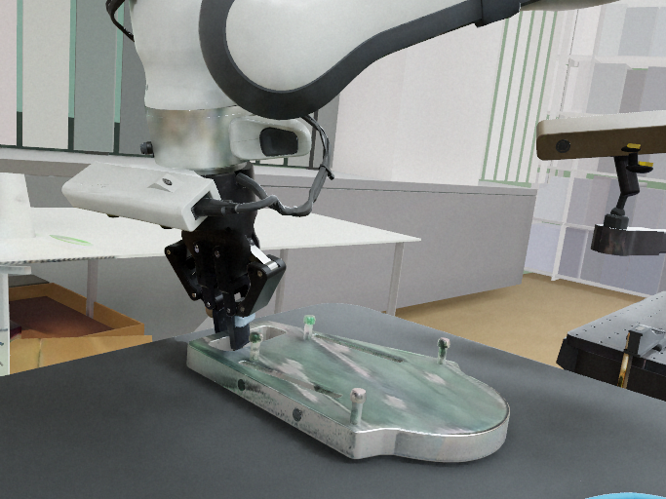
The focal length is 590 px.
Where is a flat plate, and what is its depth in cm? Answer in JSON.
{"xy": [451, 424], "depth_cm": 42.7}
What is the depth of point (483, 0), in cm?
35.7
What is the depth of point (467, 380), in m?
0.518
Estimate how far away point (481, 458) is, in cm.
43.1
